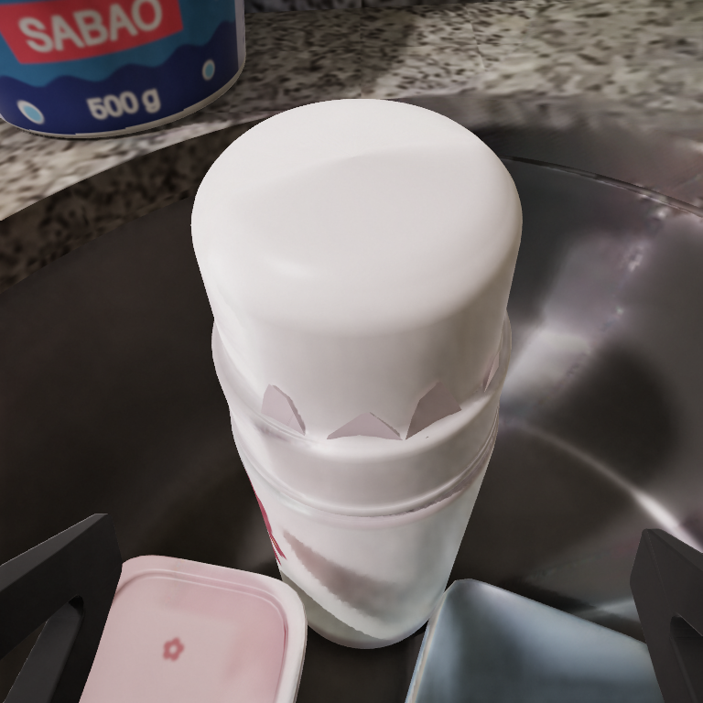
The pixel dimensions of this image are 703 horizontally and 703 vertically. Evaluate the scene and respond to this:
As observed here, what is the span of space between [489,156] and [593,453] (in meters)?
0.21

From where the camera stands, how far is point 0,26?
0.507 feet

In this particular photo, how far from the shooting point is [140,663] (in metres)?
0.17

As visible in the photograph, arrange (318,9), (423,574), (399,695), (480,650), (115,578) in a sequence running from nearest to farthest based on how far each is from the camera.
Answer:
(115,578), (423,574), (480,650), (399,695), (318,9)

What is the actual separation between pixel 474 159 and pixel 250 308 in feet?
0.15

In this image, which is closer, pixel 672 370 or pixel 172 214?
pixel 172 214

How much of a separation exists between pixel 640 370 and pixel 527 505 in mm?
77

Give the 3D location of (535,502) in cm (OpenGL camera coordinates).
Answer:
(8.3, -6.8, -26.2)

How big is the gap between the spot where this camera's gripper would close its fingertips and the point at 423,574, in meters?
0.06

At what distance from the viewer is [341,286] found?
8.2 cm

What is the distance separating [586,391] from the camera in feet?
0.86

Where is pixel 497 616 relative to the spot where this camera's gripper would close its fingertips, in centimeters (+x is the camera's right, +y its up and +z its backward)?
(4.6, -5.3, -8.7)

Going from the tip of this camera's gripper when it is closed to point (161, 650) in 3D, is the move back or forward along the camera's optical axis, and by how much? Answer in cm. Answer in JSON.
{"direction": "forward", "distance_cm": 6.6}

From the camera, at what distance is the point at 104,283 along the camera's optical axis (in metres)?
0.20

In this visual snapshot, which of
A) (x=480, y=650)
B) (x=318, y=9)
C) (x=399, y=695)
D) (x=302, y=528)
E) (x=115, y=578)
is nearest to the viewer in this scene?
(x=115, y=578)

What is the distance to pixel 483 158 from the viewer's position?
9.7cm

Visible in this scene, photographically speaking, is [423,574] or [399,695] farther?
[399,695]

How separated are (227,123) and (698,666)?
187 mm

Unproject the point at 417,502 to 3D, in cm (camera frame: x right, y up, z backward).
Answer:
(1.4, -3.2, -12.3)

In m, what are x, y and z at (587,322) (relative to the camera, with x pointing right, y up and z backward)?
(0.099, 0.012, -0.243)

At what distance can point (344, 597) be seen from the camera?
173 mm

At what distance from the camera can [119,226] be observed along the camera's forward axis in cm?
19.2

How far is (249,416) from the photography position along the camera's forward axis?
0.366 feet

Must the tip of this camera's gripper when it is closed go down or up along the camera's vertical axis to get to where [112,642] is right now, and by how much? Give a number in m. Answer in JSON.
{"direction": "down", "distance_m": 0.052}

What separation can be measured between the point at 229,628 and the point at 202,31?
0.18 m

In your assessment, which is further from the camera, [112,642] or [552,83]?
[552,83]

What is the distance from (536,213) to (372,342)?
0.16m
